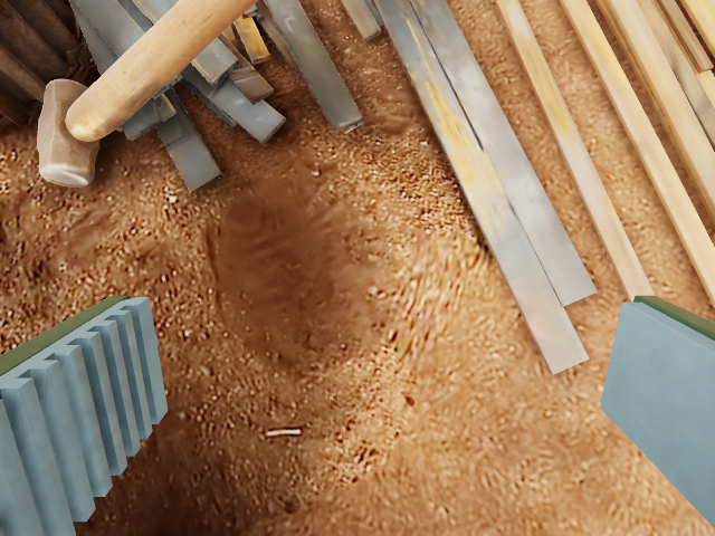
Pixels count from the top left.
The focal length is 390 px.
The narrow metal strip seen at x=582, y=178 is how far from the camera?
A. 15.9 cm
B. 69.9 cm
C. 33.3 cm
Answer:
C
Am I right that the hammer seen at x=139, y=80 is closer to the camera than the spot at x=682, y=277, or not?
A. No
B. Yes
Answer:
B
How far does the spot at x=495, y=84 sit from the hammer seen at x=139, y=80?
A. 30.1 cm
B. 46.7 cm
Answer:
A
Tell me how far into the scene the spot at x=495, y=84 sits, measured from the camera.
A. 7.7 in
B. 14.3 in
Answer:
B
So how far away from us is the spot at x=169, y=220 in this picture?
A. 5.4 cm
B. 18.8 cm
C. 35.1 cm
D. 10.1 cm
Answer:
C
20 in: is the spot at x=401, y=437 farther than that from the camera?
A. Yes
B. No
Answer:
B
